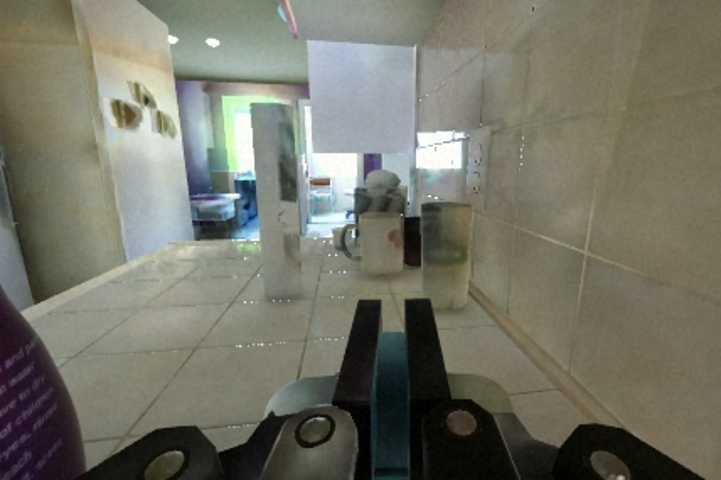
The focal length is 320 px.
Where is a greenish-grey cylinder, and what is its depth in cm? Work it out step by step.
Pixel: (452, 263)
Endpoints: (447, 202), (447, 309)
Size in pixels = 309 - 202 = 107 px
True size ≈ 15.0 cm
Distance from the camera = focal length * true size / size in pixels = 320 * 15.0 / 107 = 44.9 cm
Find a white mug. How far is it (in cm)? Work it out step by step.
Pixel: (376, 251)
Endpoints: (340, 244), (402, 244)
Size in pixels = 402 - 340 = 62 px
True size ≈ 10.9 cm
Distance from the camera = focal length * true size / size in pixels = 320 * 10.9 / 62 = 56.3 cm
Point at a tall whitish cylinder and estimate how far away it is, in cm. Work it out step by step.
Pixel: (278, 140)
Endpoints: (270, 102), (286, 299)
Size in pixels = sqrt((286 - 270)^2 + (299 - 102)^2) = 198 px
True size ≈ 26.3 cm
Distance from the camera = focal length * true size / size in pixels = 320 * 26.3 / 198 = 42.5 cm
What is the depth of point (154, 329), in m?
0.379
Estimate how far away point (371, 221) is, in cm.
53.5
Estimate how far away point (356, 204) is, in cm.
73.7
